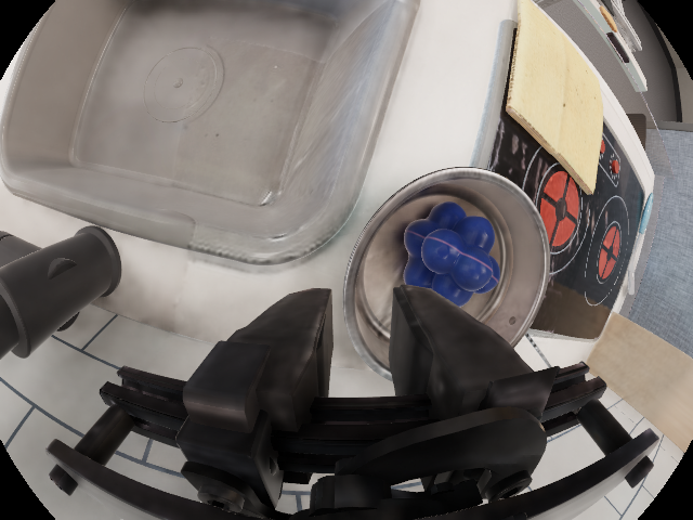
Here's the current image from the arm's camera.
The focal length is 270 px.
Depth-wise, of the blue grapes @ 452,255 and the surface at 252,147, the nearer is the blue grapes @ 452,255.
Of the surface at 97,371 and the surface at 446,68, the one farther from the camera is the surface at 446,68.
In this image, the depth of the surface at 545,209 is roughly 13.2 centimetres.
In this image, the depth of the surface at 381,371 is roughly 10.5 centimetres.
